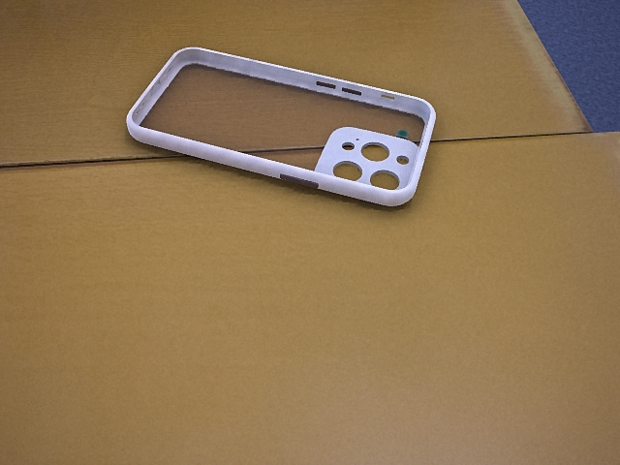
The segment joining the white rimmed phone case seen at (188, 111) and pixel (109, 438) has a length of 0.176 metres.
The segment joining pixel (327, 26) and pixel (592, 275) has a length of 0.219 metres.
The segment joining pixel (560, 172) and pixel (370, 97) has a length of 0.107 metres.
